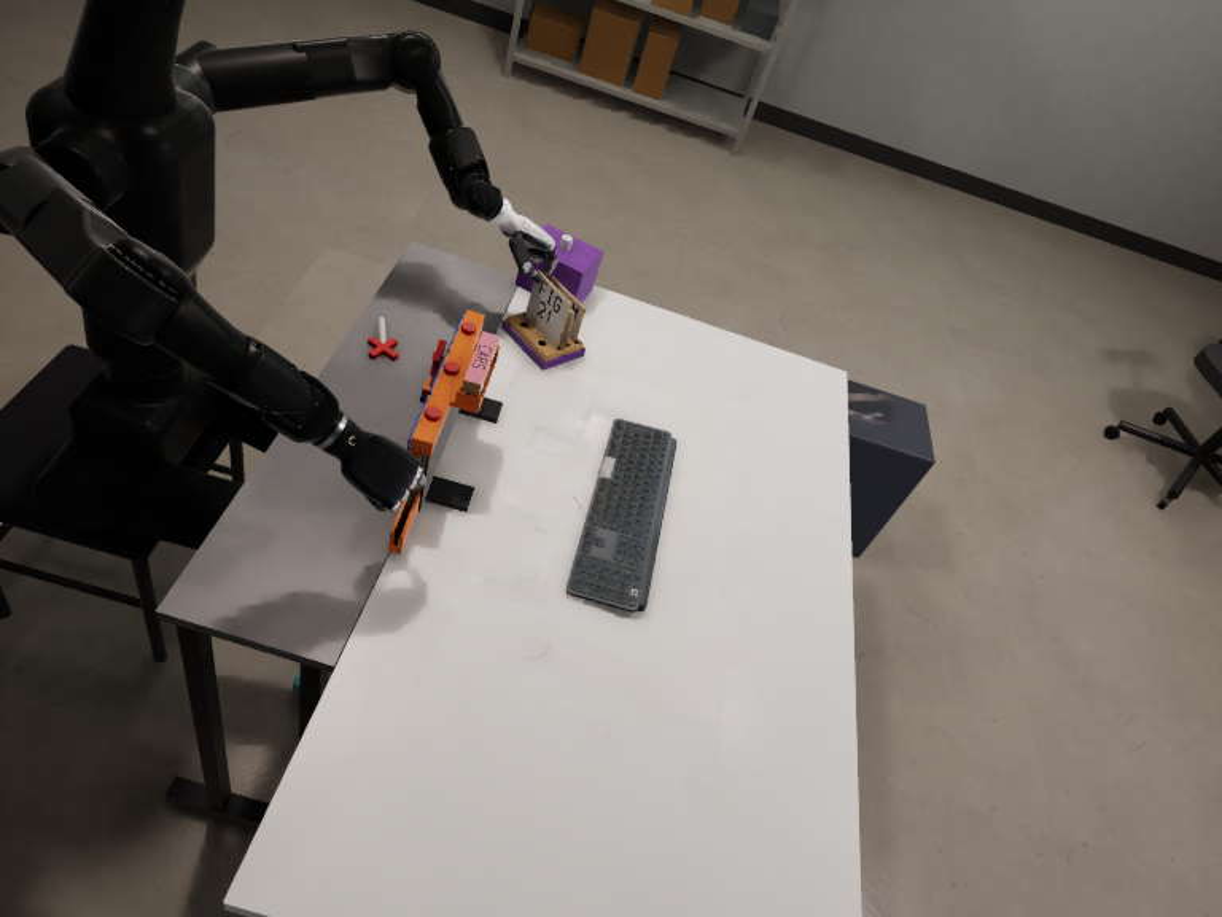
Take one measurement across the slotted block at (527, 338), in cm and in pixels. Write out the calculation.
True size ≈ 15.7 cm
Edges: (501, 325), (570, 360)
Size in pixels = √((570 − 501)² + (360 − 325)²) = 77 px
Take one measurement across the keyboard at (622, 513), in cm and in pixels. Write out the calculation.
True size ≈ 12.9 cm
Edges: (588, 504), (661, 525)
Size in pixels = √((661 − 588)² + (525 − 504)²) = 76 px
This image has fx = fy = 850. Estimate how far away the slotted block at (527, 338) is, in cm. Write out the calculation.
Depth = focal length × true size / size in pixels = 850 × 15.7 / 77 = 173.3 cm
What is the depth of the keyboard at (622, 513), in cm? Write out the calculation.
Depth = focal length × true size / size in pixels = 850 × 12.9 / 76 = 144.3 cm
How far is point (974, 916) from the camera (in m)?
1.96
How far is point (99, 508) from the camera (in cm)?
147.6
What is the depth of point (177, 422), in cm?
151.9
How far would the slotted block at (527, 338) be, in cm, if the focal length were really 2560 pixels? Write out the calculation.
Depth = focal length × true size / size in pixels = 2560 × 15.7 / 77 = 522.0 cm
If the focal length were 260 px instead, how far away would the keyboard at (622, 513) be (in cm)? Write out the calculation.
Depth = focal length × true size / size in pixels = 260 × 12.9 / 76 = 44.1 cm
